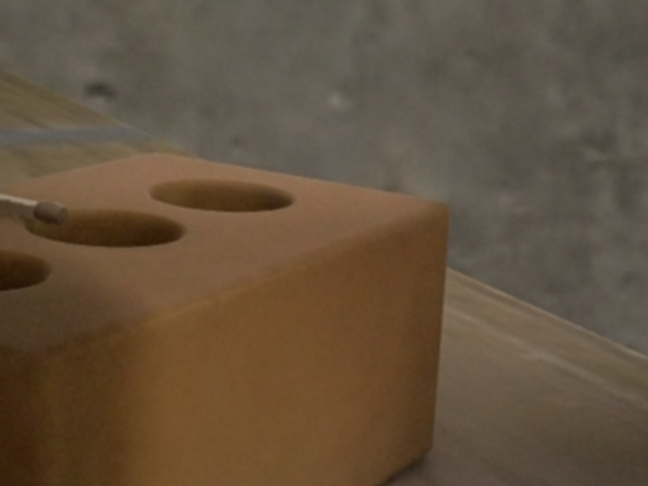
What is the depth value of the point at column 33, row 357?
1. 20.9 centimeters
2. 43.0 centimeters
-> 1
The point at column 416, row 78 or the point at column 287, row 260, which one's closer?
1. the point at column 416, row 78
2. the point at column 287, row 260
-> 2
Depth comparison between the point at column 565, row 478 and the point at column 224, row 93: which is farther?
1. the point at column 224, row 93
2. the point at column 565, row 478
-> 1
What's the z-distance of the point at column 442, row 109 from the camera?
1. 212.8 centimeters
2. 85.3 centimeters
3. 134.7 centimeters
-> 2
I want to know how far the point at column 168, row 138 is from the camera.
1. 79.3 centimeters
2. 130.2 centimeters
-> 1
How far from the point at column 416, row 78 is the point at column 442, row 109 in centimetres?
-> 2.0 centimeters.
